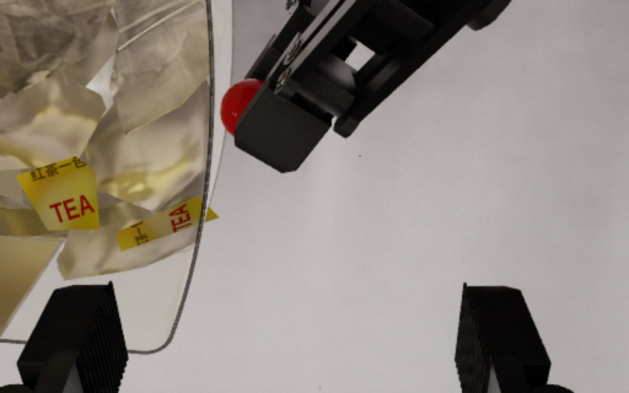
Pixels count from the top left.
Is the camera closer to the spot at (64,30) than to the spot at (92,356)? Yes or no?
no
How far does the camera sit from the spot at (90,175)? In millimetres, please. Number only.
194
How far is it from the spot at (60,14) over to the spot at (199,134)? In millimetres, please. Number only.
48
Is the spot at (476,383) farther from the camera than the spot at (60,14)? Yes or no?
no
Could you figure out which of the spot at (80,378) and the spot at (199,134) is farther away?
spot at (199,134)
For the log: distance between the spot at (476,383) and the spot at (64,30)? In millimetres, please. Number only.
133
